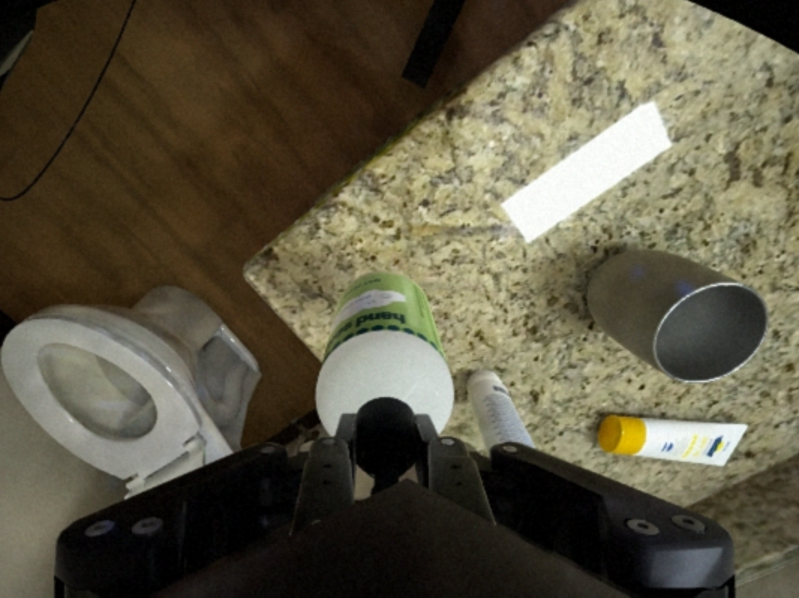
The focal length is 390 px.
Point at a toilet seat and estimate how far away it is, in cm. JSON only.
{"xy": [21, 345], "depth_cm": 85.8}
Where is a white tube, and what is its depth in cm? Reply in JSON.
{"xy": [693, 436], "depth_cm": 42.3}
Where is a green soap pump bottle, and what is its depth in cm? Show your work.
Pixel: (371, 313)
Endpoints: (325, 353), (443, 351)
Apparent size = sqrt((443 - 325)^2 + (353 - 351)^2) = 118 px
Physical size ≈ 5.8 cm
Depth = focal length * physical size / apparent size = 390 * 5.8 / 118 = 19.2 cm
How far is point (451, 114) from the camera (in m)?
0.33
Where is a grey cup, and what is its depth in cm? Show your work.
Pixel: (657, 304)
Endpoints: (649, 365), (700, 263)
Apparent size = sqrt((700 - 649)^2 + (365 - 263)^2) = 114 px
Physical size ≈ 8.2 cm
Depth = focal length * physical size / apparent size = 390 * 8.2 / 114 = 28.1 cm
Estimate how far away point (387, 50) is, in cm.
102.4
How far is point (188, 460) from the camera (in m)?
0.93
